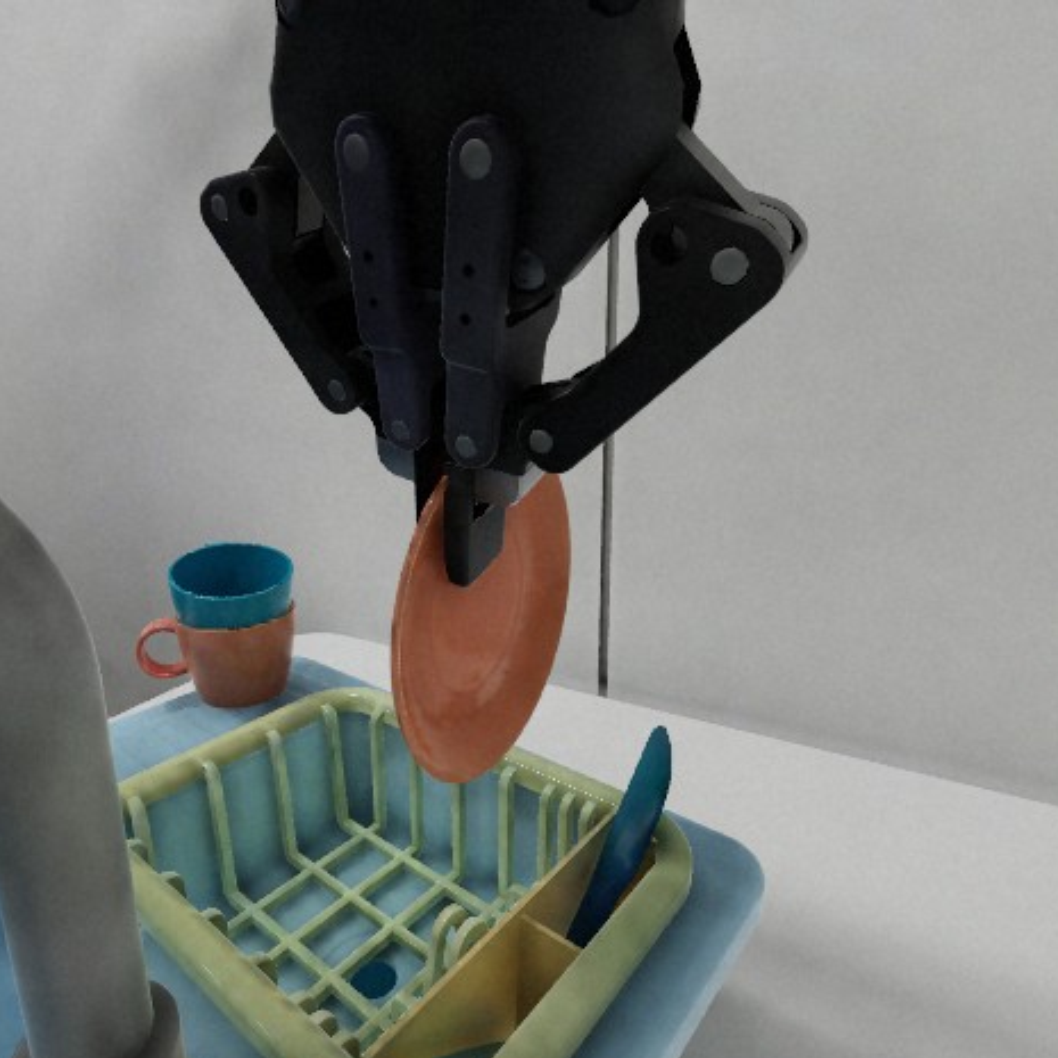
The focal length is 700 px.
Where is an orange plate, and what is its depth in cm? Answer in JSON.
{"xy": [497, 656], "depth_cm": 21.4}
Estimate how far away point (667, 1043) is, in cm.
17.4
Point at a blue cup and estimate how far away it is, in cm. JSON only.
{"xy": [249, 572], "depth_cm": 36.2}
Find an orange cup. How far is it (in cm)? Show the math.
Position in the image: (224, 663)
Opposite edges: (143, 670), (292, 650)
Size in the image = sqrt((292 - 143)**2 + (670 - 650)**2) = 150 px
Physical size ~ 7.1 cm
Depth = focal length * physical size / size in the image = 700 * 7.1 / 150 = 33.1 cm
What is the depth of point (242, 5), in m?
0.59
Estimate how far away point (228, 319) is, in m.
0.69
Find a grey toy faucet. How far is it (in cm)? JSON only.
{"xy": [48, 820], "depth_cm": 9.4}
